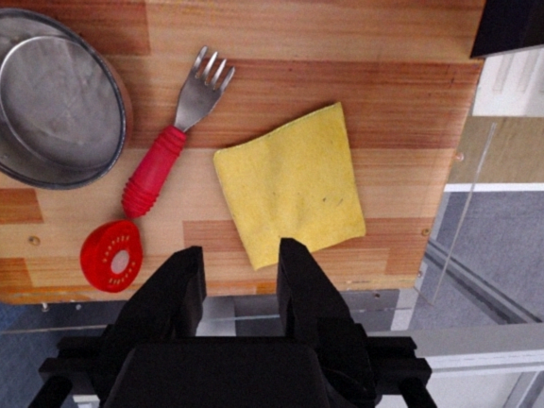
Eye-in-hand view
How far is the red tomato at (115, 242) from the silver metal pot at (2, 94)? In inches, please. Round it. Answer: About 5 in, straight-line.
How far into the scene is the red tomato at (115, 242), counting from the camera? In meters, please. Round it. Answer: Looks like 0.19 m.
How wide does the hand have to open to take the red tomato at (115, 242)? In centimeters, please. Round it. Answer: Something like 5 cm.
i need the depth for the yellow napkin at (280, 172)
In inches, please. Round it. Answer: It's about 8 in away.
